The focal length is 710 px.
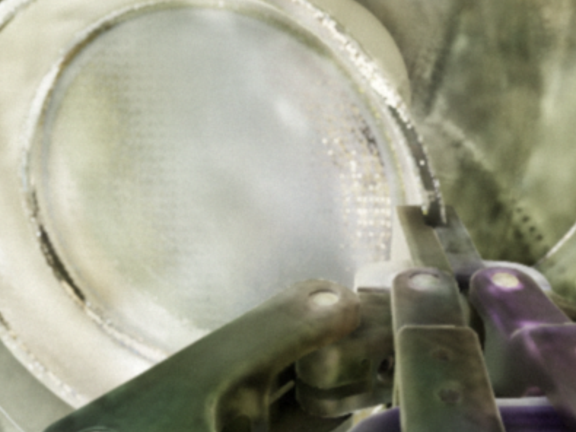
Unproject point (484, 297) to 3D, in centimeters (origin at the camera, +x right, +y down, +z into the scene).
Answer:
(3.4, 1.4, 12.0)

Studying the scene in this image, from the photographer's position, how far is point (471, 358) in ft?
0.31

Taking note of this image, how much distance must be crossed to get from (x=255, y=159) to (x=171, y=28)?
0.131ft

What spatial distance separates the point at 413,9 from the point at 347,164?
124 mm

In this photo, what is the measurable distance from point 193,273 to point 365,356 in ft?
0.32

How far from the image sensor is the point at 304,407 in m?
0.12

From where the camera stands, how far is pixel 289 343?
109 mm

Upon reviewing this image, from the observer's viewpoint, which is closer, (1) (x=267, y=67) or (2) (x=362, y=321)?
(2) (x=362, y=321)

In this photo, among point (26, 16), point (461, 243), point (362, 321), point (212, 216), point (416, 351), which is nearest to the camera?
point (416, 351)

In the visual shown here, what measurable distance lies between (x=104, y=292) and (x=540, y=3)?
19.1 centimetres

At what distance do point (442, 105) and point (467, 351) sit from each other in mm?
208

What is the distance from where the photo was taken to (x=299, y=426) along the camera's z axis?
123mm

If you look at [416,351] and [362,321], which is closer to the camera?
[416,351]

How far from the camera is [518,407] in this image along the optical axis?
96 millimetres

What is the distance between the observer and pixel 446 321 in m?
0.11

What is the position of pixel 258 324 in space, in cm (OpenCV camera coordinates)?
(-0.5, 1.7, 11.2)

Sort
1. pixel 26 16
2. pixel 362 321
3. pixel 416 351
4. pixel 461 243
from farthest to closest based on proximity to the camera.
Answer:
pixel 26 16
pixel 461 243
pixel 362 321
pixel 416 351

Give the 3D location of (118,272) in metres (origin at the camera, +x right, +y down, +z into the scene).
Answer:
(-0.051, 0.017, 0.217)

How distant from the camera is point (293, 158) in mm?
186

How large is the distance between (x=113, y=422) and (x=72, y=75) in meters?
0.13

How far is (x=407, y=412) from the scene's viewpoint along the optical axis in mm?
86

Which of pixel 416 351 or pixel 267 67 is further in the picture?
pixel 267 67

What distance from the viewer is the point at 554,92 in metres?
0.28
